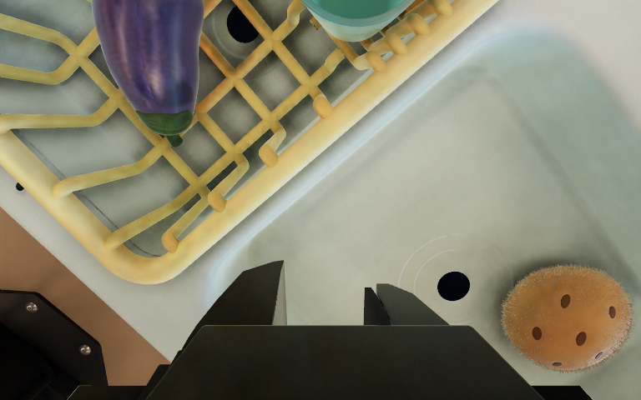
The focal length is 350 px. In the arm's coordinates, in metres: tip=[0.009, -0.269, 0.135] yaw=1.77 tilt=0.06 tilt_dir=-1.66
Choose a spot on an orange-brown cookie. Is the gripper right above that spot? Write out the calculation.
Orange-brown cookie: pixel (541, 320)
Where the gripper would land: (332, 219)
Error right in the image ~ 0.101 m
Error up in the image ~ -0.040 m
Image right, in the arm's axes = (cos(yaw), sin(yaw)) = (cos(1.77), sin(1.77)) = (-0.198, 0.980)
Image up, in the arm's axes = (-sin(yaw), cos(yaw)) = (-0.980, -0.198)
Move = error right * image right + error up * image up = 0.101 * (-0.198, 0.980) + (-0.040) * (-0.980, -0.198) = (0.019, 0.107) m
Goal = tip + move = (0.009, -0.269) + (0.019, 0.107) = (0.028, -0.162) m
Length of the move = sqrt(0.019**2 + 0.107**2) = 0.109 m
Lined up (within 0.02 m)? 0.109 >= 0.02, so no
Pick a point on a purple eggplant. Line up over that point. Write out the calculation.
Purple eggplant: pixel (167, 94)
Where the gripper would land: (332, 219)
Error right in the image ~ -0.064 m
Error up in the image ~ 0.063 m
Image right, in the arm's axes = (cos(yaw), sin(yaw)) = (cos(1.77), sin(1.77)) = (-0.198, 0.980)
Image up, in the arm's axes = (-sin(yaw), cos(yaw)) = (-0.980, -0.198)
Move = error right * image right + error up * image up = -0.064 * (-0.198, 0.980) + 0.063 * (-0.980, -0.198) = (-0.049, -0.075) m
Goal = tip + move = (0.009, -0.269) + (-0.049, -0.075) = (-0.040, -0.344) m
Length of the move = sqrt((-0.049)**2 + (-0.075)**2) = 0.090 m
Lined up before the move (within 0.02 m)? 0.090 >= 0.02, so no
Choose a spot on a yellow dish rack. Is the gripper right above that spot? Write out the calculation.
Yellow dish rack: pixel (28, 168)
Where the gripper would land: (332, 219)
Error right in the image ~ -0.105 m
Error up in the image ~ 0.037 m
Image right, in the arm's axes = (cos(yaw), sin(yaw)) = (cos(1.77), sin(1.77)) = (-0.198, 0.980)
Image up, in the arm's axes = (-sin(yaw), cos(yaw)) = (-0.980, -0.198)
Move = error right * image right + error up * image up = -0.105 * (-0.198, 0.980) + 0.037 * (-0.980, -0.198) = (-0.015, -0.110) m
Goal = tip + move = (0.009, -0.269) + (-0.015, -0.110) = (-0.006, -0.379) m
Length of the move = sqrt((-0.015)**2 + (-0.110)**2) = 0.111 m
Lined up (within 0.02 m)? 0.111 >= 0.02, so no
